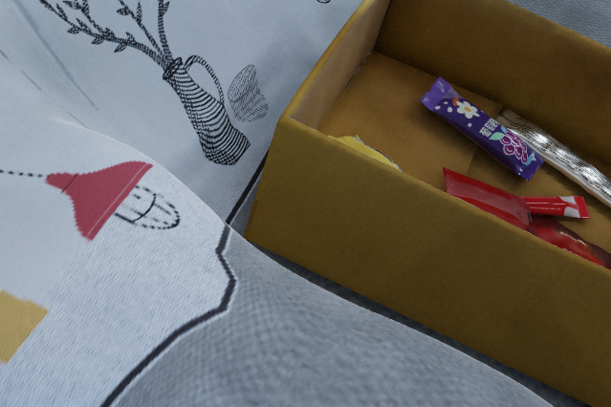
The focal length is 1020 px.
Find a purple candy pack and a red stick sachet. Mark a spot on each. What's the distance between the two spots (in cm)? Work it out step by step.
Purple candy pack: at (440, 99), depth ≈ 86.0 cm
Red stick sachet: at (558, 205), depth ≈ 83.0 cm
Gap in the image plane ≈ 12.7 cm
Depth gap = 86.0 - 83.0 = 3.0 cm
Total distance = √(gap in the image plane² + depth gap²) = √(12.7² + 3.0²) = 13.0 cm
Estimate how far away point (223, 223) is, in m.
0.566
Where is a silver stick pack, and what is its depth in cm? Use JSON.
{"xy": [523, 127], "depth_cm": 88.6}
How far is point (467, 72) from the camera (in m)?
0.911
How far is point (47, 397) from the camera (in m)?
0.465
